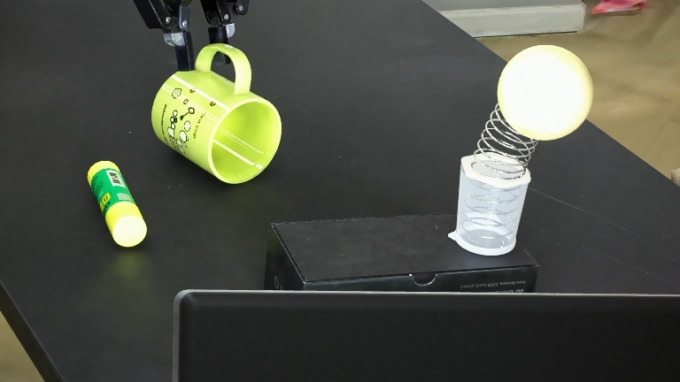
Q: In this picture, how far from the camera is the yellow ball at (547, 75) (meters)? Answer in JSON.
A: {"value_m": 1.34}
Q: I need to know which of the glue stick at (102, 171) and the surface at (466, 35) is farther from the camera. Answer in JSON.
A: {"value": "surface at (466, 35)"}
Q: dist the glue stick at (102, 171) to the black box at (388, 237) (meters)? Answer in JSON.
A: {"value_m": 0.30}
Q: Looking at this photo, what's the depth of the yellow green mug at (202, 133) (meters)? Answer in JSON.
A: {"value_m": 1.65}
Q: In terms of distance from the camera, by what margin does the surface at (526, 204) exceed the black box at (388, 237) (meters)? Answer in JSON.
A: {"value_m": 0.25}
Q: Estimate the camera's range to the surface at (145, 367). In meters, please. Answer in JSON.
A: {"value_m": 1.39}
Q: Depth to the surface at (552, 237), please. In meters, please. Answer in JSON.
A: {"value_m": 1.65}
